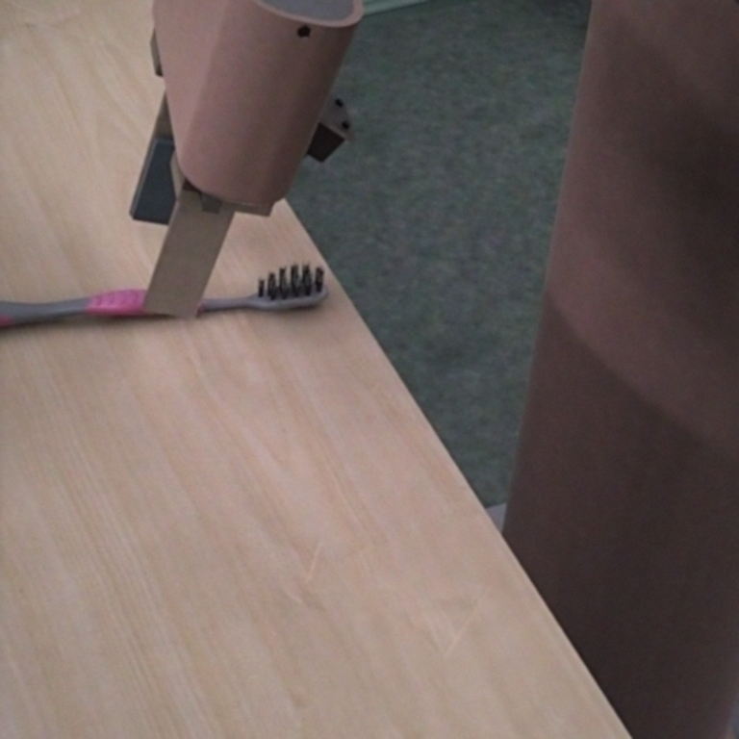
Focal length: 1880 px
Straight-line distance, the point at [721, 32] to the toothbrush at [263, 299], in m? approx. 0.243m
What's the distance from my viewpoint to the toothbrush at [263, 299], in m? approx. 0.824m
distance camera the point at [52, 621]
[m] approx. 0.692m
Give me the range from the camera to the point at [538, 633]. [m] approx. 0.703m
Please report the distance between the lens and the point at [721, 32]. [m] approx. 0.855m
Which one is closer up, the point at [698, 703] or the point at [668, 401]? the point at [668, 401]
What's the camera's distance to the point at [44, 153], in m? approx. 0.903m
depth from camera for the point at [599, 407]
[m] approx. 1.031m
